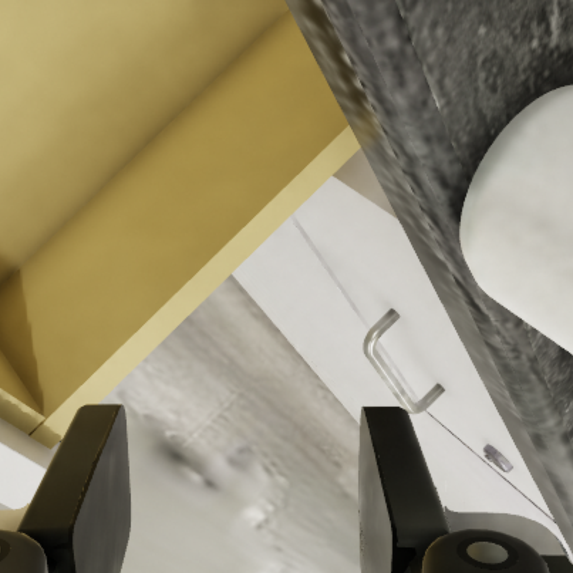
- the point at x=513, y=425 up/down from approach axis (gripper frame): Down by 0.119 metres.
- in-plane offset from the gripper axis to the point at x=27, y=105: Left by 0.089 metres; up by 0.041 metres.
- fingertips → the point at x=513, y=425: 0.329 metres.
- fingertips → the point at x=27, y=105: 0.246 metres.
